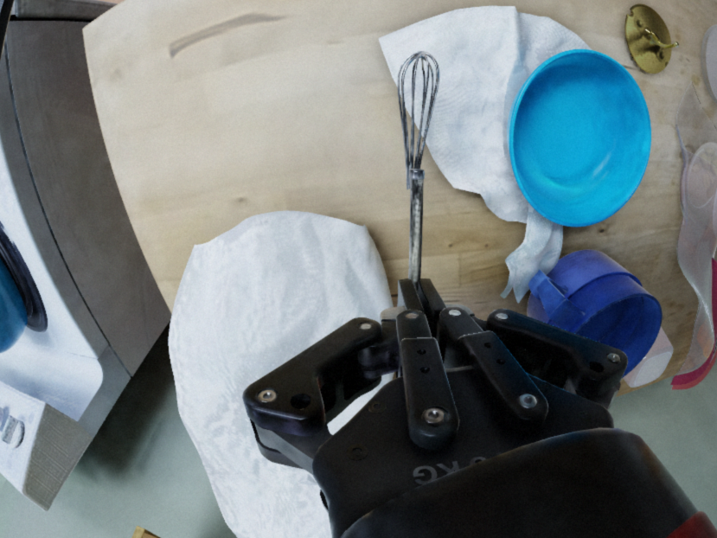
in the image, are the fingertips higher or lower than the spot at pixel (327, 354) higher
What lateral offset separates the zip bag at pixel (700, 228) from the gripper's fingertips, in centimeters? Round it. right by 27
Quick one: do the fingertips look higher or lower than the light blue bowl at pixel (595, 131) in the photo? lower
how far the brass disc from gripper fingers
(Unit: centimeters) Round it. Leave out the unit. 27
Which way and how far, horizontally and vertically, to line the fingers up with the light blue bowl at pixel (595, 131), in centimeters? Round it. right by 15 / up by 10
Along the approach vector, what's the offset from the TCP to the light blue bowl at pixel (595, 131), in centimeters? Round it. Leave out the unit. 5
